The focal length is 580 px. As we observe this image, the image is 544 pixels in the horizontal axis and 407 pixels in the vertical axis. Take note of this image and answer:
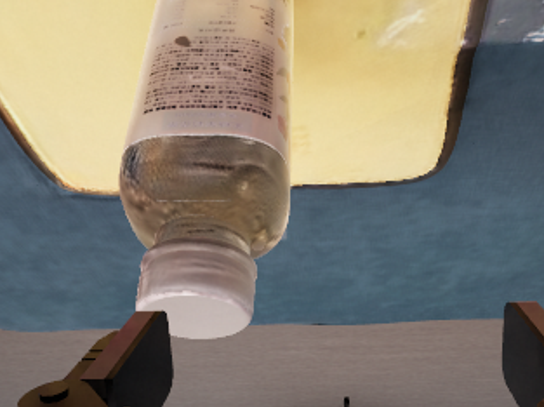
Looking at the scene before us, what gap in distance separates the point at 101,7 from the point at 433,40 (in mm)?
179

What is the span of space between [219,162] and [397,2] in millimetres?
162

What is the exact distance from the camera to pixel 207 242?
189mm

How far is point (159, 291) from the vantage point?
0.18 metres

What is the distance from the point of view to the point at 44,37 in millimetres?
332

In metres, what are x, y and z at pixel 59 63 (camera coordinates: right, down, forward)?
(-0.120, -0.080, 0.347)

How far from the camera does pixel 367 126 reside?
37.7 centimetres

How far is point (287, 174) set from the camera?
215 mm

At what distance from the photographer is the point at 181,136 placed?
0.20 meters

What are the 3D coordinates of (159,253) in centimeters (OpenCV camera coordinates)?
(-3.6, 1.6, 19.2)

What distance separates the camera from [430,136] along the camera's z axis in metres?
0.38

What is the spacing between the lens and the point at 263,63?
8.93 inches

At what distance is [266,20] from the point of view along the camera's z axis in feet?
0.80

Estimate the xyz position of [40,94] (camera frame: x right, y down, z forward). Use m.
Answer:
(-0.139, -0.065, 0.368)

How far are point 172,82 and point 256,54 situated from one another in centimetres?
3.4
